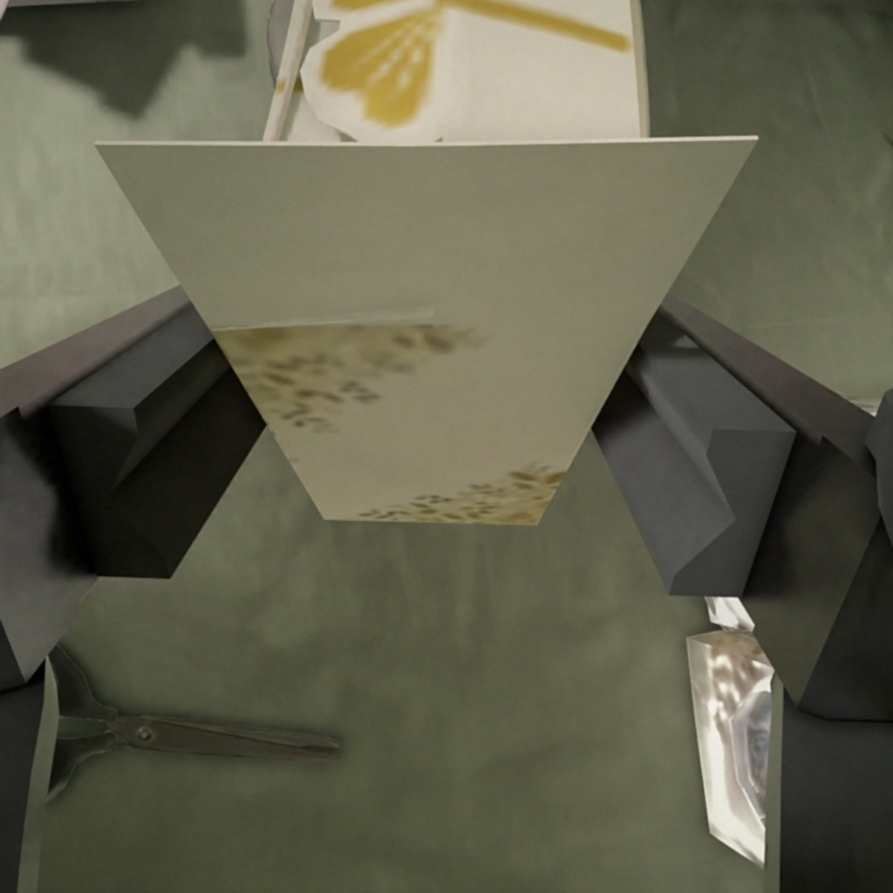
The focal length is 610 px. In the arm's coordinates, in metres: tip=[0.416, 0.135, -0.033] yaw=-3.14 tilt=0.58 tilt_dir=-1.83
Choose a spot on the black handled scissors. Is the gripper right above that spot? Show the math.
Black handled scissors: pixel (68, 757)
Going straight down, the gripper lands at: (409, 366)
Error right in the image ≈ -0.111 m
Error up in the image ≈ -0.138 m
Image right, in the arm's axes = (cos(yaw), sin(yaw)) = (cos(-3.14), sin(-3.14)) = (-1.000, -0.002)
Image up, in the arm's axes = (-sin(yaw), cos(yaw)) = (0.002, -1.000)
Move = error right × image right + error up × image up = -0.111 × (-1.000, -0.002) + (-0.138) × (0.002, -1.000) = (0.111, 0.138) m
Goal = tip + move = (0.416, 0.135) + (0.111, 0.138) = (0.527, 0.273) m
Distance to move = √(0.111² + 0.138²) = 0.177 m
Lined up (within 0.02 m)? 0.177 ≥ 0.02, so no
